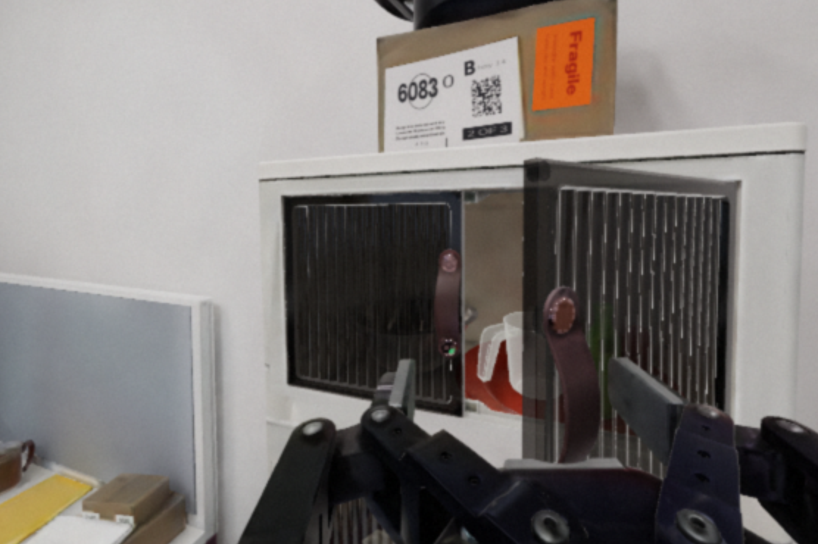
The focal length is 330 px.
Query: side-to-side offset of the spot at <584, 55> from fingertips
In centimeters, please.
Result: 11.1 cm to the right
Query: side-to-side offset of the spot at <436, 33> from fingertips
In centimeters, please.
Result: 3.1 cm to the left
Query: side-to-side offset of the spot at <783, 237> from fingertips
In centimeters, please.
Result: 19.6 cm to the right
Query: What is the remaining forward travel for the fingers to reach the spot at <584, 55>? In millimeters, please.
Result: 166 mm
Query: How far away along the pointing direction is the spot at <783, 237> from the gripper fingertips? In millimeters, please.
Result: 55 mm
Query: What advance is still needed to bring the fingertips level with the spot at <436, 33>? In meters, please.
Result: 0.220 m
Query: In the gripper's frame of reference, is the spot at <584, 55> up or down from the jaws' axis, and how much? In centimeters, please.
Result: 22.5 cm up
